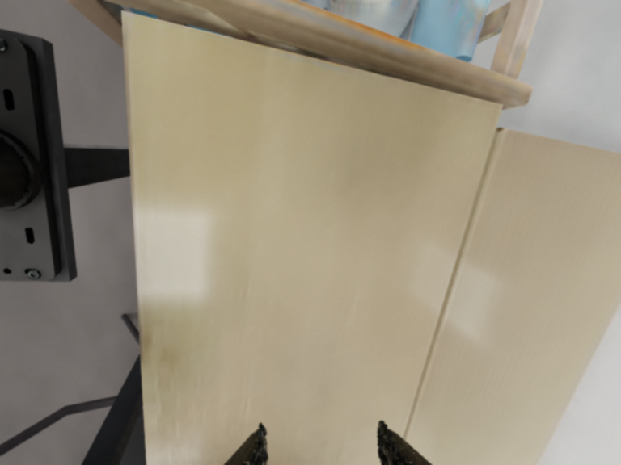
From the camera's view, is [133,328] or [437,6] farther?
[133,328]

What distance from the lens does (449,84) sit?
0.306 m

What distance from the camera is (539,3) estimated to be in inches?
12.60

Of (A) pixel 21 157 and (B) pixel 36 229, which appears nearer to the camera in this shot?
(A) pixel 21 157

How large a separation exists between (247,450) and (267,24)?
0.311 metres

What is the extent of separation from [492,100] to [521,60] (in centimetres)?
6.6

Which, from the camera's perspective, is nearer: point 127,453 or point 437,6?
point 437,6

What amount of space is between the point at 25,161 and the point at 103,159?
144 millimetres

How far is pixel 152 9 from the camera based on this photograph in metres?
0.248

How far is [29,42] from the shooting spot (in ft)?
0.652

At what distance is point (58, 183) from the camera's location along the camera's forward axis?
0.752ft

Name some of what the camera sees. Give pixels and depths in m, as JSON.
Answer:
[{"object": "chair", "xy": [44, 425], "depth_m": 0.573}]

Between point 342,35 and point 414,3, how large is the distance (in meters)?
0.302

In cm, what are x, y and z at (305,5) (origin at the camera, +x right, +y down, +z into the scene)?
(-0.5, -20.4, 23.1)

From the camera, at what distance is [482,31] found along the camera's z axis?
385 mm

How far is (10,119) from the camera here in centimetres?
20.2

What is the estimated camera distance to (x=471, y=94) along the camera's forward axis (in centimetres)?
32.5

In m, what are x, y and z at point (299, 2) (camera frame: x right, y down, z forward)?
(-0.010, -0.206, 0.229)
